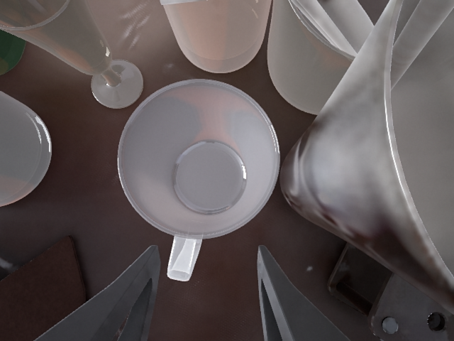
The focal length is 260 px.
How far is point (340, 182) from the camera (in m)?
0.065
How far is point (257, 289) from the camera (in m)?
0.196
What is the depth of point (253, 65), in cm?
21.9
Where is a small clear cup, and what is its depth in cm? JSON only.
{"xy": [196, 153], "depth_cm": 20.5}
